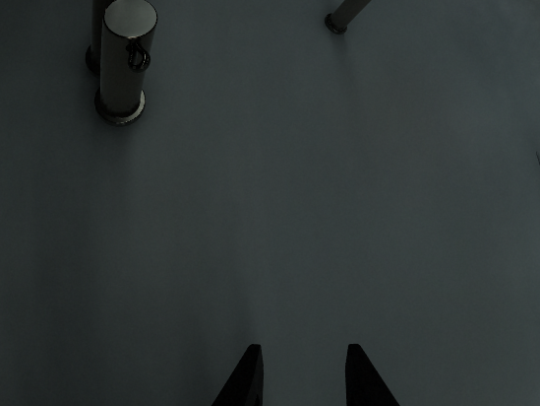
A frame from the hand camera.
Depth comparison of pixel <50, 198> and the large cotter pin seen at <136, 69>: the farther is pixel <50, 198>.
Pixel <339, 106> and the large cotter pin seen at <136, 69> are 15 cm apart.
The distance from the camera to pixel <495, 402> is 22 cm.
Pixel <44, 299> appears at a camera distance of 13 cm.
